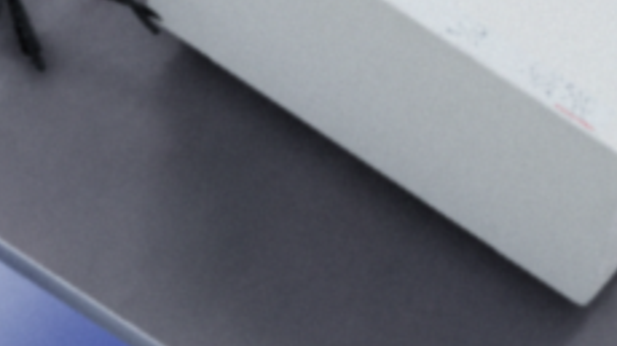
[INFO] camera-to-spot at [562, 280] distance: 2.78 m.
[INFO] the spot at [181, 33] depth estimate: 2.87 m.
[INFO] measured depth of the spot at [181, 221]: 2.83 m.
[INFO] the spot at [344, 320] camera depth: 2.80 m.
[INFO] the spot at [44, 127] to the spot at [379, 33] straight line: 0.27 m.
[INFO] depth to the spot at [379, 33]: 2.72 m.
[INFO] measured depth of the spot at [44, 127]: 2.86 m.
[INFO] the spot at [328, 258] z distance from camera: 2.83 m.
